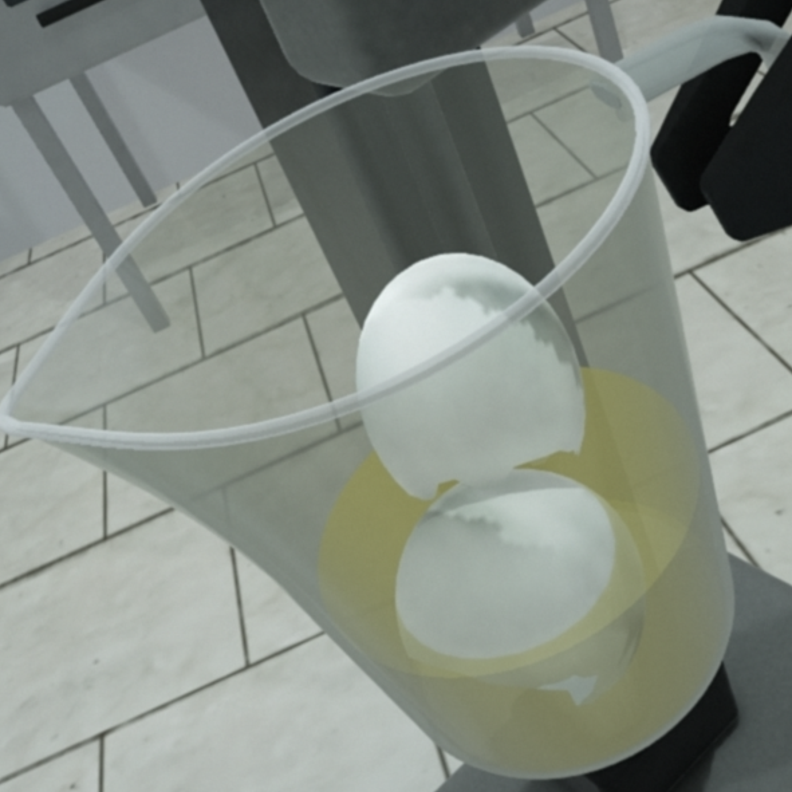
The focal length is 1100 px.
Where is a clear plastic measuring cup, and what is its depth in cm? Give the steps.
Position in the image: (603, 563)
Edges: (305, 612), (734, 17)
Size in pixels = sqrt((734 - 305)**2 + (612 - 17)**2) = 734 px
Actual size ~ 11.4 cm
Depth = focal length * actual size / size in pixels = 1100 * 11.4 / 734 = 17.1 cm
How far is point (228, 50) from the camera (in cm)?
62.4
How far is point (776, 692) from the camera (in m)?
1.011
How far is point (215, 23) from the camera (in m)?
0.615
